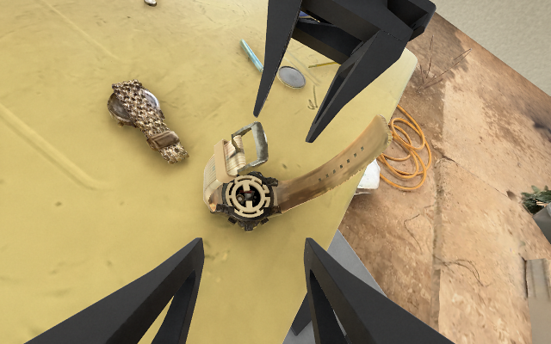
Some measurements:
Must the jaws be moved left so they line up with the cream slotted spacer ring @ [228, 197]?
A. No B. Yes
B
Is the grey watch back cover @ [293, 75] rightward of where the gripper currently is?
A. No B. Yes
B
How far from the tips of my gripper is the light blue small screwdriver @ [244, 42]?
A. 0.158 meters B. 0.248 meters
B
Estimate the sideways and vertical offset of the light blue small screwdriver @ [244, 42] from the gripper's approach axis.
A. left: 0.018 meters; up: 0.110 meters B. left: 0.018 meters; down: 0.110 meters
A
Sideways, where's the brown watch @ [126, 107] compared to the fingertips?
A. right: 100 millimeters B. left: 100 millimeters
B
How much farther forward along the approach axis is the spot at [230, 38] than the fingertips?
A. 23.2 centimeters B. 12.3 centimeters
A
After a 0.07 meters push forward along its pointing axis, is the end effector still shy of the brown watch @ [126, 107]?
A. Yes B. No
A
